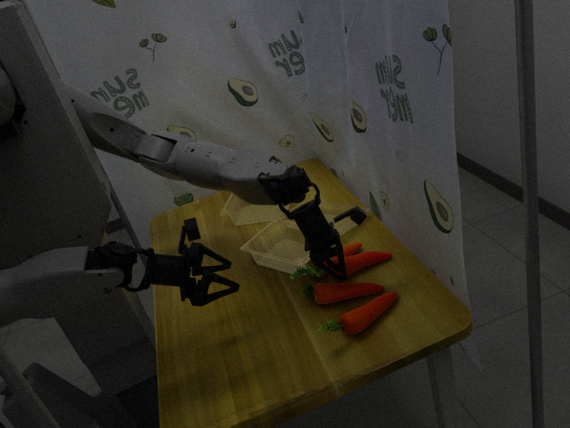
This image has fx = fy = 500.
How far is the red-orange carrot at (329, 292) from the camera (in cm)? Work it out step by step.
Actual span ≈ 14.9 cm
Edges: (300, 292), (372, 293)
Apparent span = √((372 - 300)² + (293 - 292)²) = 72 px
Depth = focal length × actual span / apparent span = 500 × 14.9 / 72 = 103.5 cm
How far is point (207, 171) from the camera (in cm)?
110.5
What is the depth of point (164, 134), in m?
1.25
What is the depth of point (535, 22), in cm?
198.2
